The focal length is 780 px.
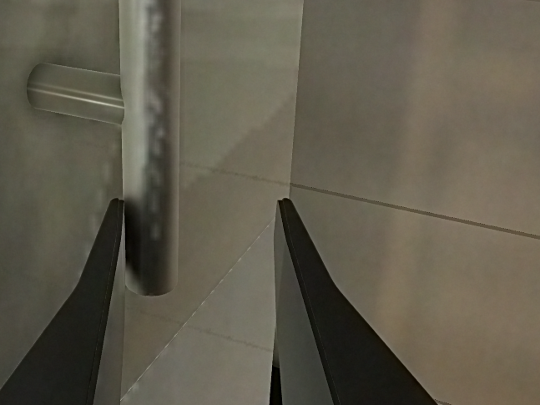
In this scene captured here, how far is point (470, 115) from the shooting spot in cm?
66.8

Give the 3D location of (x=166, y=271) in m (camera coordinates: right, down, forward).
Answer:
(-0.023, 0.015, 0.171)

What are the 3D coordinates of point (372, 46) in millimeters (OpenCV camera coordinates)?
(86, -133, 672)

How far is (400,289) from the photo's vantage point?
758 millimetres

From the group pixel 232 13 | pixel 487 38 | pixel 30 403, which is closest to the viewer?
pixel 30 403

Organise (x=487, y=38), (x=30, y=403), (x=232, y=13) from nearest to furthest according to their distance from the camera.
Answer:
(x=30, y=403) < (x=232, y=13) < (x=487, y=38)

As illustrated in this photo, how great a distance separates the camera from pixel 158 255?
0.552 ft

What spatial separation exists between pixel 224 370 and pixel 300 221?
0.630 ft

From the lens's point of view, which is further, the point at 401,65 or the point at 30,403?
the point at 401,65

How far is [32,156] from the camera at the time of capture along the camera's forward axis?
0.557ft

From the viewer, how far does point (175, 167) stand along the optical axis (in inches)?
6.40

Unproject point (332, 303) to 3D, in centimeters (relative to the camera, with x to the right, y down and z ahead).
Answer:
(1.1, 1.8, 14.6)

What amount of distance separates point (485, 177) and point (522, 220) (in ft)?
0.154

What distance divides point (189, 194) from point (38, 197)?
0.089 meters

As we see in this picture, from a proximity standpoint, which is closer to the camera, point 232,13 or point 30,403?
point 30,403

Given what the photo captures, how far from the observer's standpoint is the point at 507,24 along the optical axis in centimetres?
62.8

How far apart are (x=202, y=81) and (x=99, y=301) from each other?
0.407ft

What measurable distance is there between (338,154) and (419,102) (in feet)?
0.291

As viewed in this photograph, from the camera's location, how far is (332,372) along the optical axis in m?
0.133

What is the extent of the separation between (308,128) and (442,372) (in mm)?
268

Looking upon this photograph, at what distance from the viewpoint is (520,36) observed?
2.063ft

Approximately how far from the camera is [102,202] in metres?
0.204
